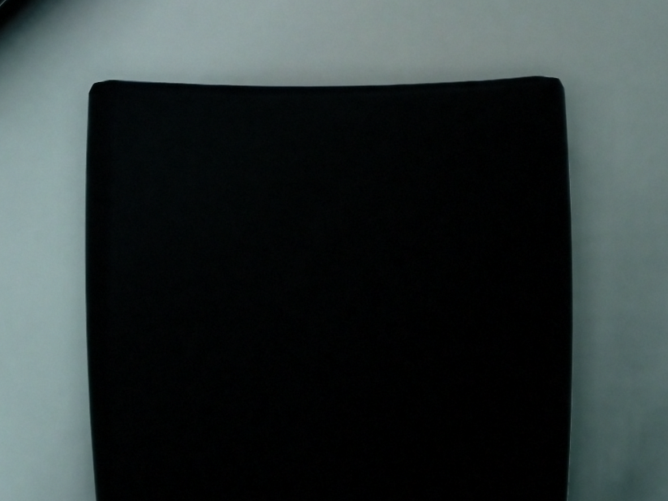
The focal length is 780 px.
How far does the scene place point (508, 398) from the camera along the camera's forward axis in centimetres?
7.6

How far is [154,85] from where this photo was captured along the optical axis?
77 millimetres

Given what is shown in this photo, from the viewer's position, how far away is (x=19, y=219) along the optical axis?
10.7 centimetres

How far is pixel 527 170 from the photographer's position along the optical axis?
0.076m

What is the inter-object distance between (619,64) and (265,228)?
0.063 metres

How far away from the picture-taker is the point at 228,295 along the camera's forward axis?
0.246ft

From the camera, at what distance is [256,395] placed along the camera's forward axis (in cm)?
7.5

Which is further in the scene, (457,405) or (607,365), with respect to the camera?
(607,365)

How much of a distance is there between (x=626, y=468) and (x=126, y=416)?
6.9 centimetres

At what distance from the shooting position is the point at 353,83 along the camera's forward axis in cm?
10.9

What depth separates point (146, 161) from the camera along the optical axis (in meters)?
0.076

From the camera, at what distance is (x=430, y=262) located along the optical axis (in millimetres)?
75

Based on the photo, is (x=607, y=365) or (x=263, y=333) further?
(x=607, y=365)

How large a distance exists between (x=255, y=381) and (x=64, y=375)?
43 millimetres

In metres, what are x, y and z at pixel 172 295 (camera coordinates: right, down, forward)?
(-0.016, 0.004, 0.075)

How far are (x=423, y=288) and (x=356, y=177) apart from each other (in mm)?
12

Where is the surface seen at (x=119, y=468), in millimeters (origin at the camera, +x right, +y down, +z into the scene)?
(-21, 21, 77)

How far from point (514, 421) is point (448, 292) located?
14mm

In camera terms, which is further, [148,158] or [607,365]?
[607,365]

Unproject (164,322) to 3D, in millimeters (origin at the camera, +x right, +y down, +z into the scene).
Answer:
(-16, 7, 75)
